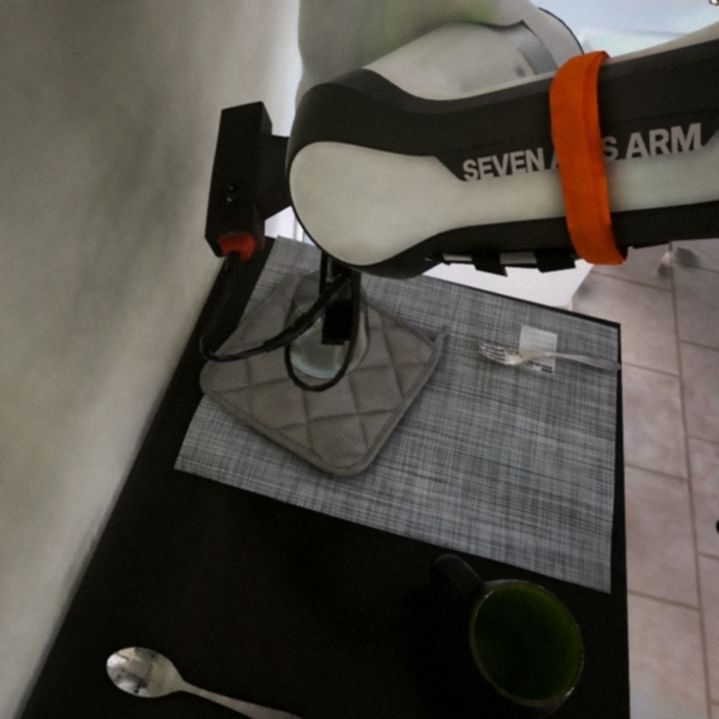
From where the picture was taken, point (283, 528) is about 0.603 m away.
Relative to the camera, the silver spoon @ (135, 675) sits at a depth of 0.519 m.
Looking through the camera, the silver fork @ (520, 359) is about 0.738 m away.
In this image, the depth of point (153, 585) is roughly 0.561 m.
The distance between the lens and the mug @ (511, 667) is 0.556 m.
The actual distance between point (551, 46) and the silver spoon @ (135, 675) is close to 0.544 m.
A string stretched from the mug @ (511, 667) to the silver fork @ (520, 359) would measure 0.333 m.
The distance from the camera to point (628, 93) comes out to 0.195 m.
